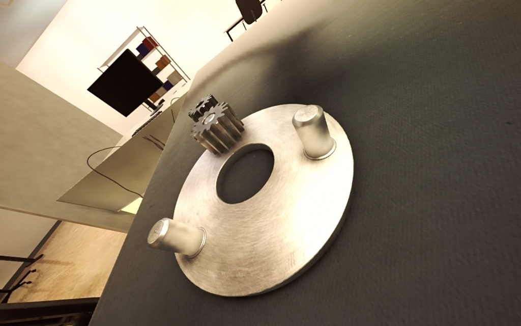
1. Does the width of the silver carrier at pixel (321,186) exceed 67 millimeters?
yes
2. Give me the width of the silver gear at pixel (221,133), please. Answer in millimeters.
About 41 millimeters, judging by the image.
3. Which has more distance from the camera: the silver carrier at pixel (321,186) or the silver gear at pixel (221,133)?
The silver gear is the farther one.
